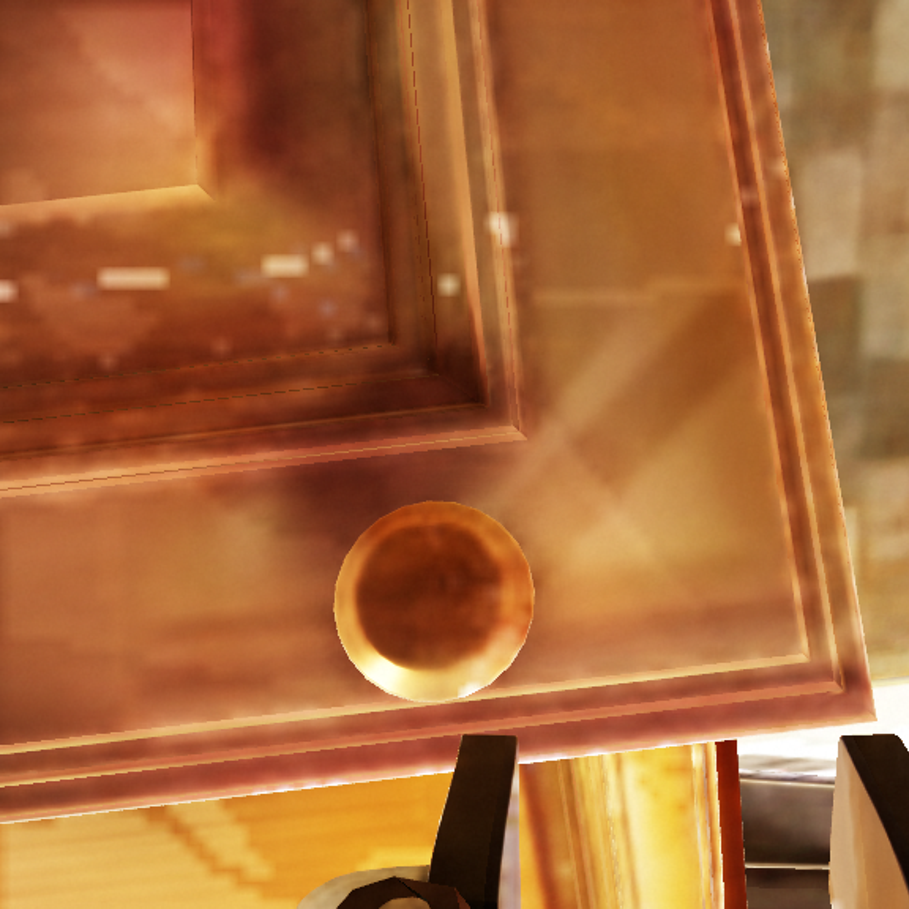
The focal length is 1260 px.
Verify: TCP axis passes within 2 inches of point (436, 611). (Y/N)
Y
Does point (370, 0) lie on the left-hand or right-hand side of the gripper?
left
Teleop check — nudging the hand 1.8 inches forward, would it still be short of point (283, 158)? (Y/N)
Y
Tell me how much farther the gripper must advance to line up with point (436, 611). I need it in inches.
1.5 inches
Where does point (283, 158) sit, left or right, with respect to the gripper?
left
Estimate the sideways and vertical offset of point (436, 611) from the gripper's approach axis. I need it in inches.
1.3 inches to the left / 0.4 inches up
